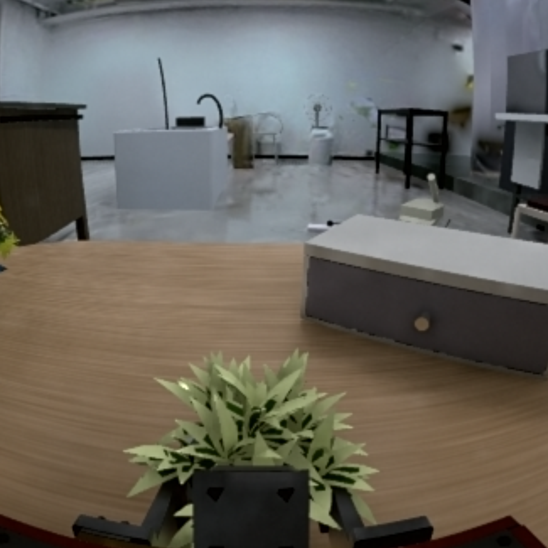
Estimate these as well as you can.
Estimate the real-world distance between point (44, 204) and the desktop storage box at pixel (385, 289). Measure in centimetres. Best guess: 157.6 cm.
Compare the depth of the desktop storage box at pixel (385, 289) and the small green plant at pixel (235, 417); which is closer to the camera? The small green plant is closer.
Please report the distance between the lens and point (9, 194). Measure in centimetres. That's 114.2 cm.
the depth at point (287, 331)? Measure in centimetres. The depth is 36.1 cm.
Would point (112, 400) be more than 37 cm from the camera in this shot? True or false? false
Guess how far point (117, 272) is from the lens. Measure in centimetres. Point (117, 272) sits about 47.0 cm away.
